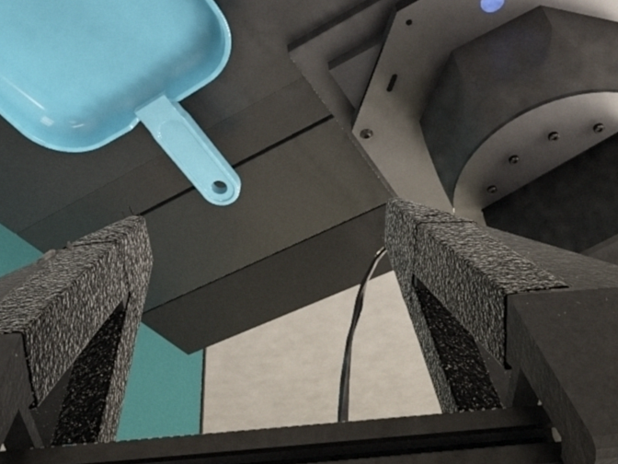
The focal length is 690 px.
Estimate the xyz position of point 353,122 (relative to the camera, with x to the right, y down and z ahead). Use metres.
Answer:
(0.028, -0.068, 0.433)

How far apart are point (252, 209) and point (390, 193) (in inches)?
4.03

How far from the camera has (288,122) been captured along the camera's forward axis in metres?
0.45

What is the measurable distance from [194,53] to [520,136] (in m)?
0.19

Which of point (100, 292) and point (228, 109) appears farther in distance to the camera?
point (228, 109)

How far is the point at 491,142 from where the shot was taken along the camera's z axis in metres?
0.35

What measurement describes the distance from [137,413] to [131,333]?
0.63m

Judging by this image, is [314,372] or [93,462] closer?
[93,462]

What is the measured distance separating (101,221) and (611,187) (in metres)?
0.35

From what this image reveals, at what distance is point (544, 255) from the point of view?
4.66 inches

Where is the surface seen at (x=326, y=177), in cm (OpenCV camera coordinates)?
(1.3, -3.9, 49.1)

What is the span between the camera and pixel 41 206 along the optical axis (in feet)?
1.62

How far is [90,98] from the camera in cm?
41.6

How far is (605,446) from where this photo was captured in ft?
0.26

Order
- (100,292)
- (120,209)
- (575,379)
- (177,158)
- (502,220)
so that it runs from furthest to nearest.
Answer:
1. (120,209)
2. (177,158)
3. (502,220)
4. (100,292)
5. (575,379)

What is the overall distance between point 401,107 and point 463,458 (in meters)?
0.35

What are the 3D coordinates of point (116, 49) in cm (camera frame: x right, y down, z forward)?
(-11.0, -10.4, 39.2)

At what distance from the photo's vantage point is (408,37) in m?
0.39

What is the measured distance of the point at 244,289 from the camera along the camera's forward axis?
1.901 ft

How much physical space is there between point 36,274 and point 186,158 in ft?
1.02

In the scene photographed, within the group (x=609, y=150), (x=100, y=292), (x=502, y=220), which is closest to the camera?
(x=100, y=292)

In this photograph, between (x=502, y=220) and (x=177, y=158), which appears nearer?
(x=502, y=220)

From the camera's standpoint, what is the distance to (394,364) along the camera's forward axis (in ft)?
6.84
